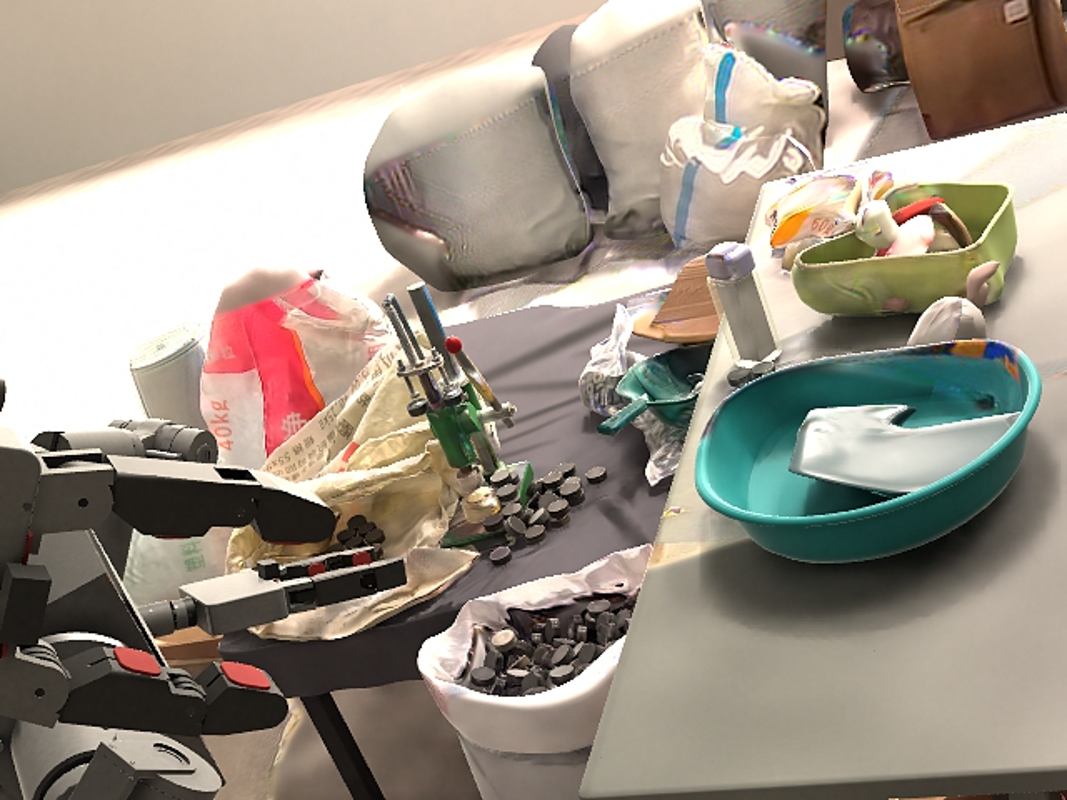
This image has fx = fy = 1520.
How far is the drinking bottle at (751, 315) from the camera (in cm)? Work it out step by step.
Physical span ≈ 6.9 cm
Endpoints: (722, 325), (770, 309)
Apparent span = √((770 - 722)² + (325 - 309)²) = 51 px
Distance = focal length · physical span / apparent span = 1520 · 6.9 / 51 = 205.6 cm
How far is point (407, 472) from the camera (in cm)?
243.6
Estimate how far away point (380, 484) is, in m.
2.515
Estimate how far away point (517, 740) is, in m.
1.952
